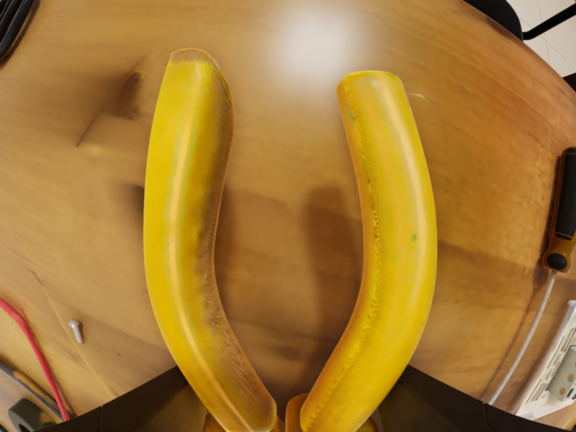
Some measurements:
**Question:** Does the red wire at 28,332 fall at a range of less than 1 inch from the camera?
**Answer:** No.

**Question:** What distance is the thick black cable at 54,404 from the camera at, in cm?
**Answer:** 8.4 centimetres.

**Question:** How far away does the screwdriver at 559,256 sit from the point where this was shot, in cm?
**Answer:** 6.8 centimetres.

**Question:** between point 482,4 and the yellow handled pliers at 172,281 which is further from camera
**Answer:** Point 482,4.

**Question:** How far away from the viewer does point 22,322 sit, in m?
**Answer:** 0.079 metres.

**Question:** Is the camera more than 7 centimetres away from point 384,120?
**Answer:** No.

